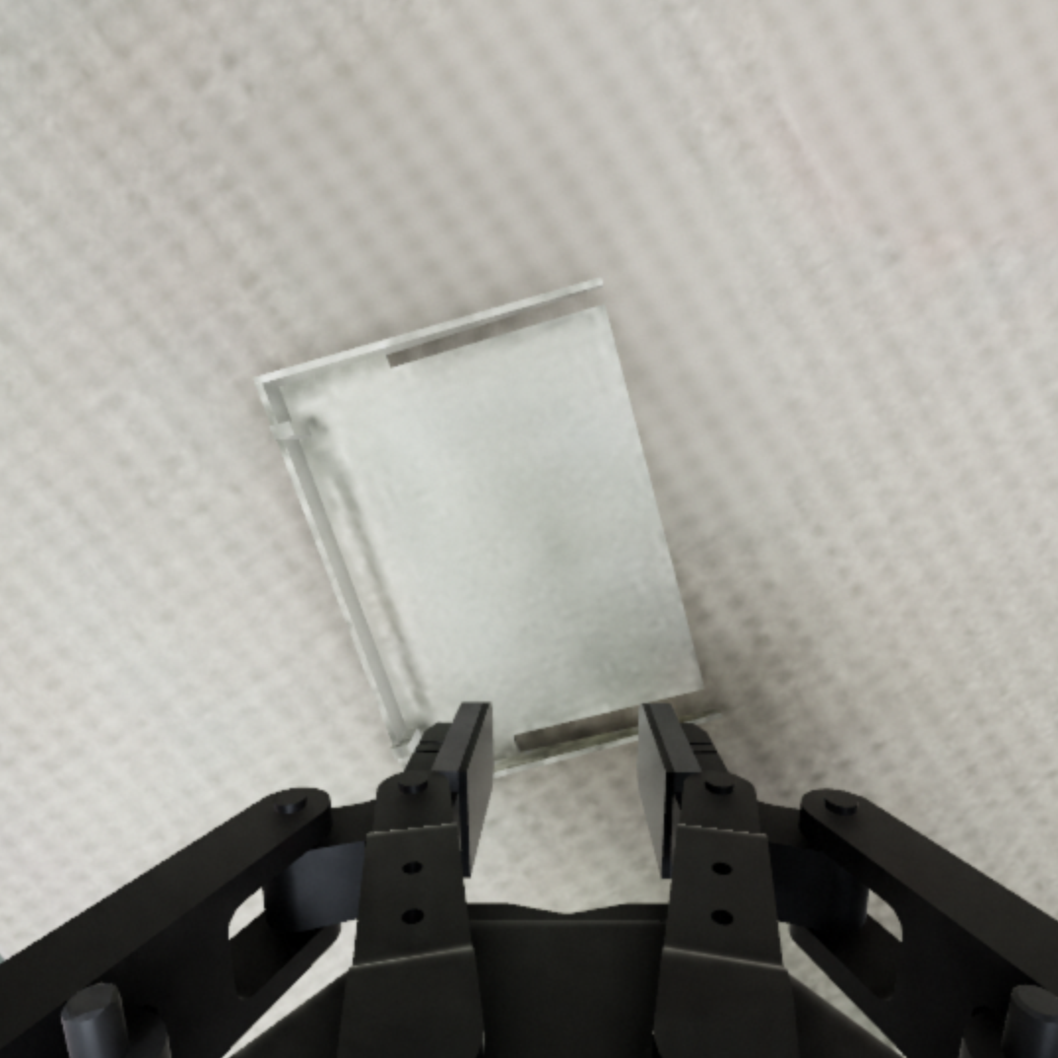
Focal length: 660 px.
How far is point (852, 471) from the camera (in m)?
0.208
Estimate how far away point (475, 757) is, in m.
0.130
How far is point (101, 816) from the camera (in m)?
0.236
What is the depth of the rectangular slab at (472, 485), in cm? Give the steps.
True size ≈ 14.4 cm
Opposite edges: (427, 327), (553, 762)
Size in the image = √((553 - 427)² + (762 - 327)²) = 453 px
Distance from the camera = focal length · true size / size in the image = 660 · 14.4 / 453 = 21.0 cm
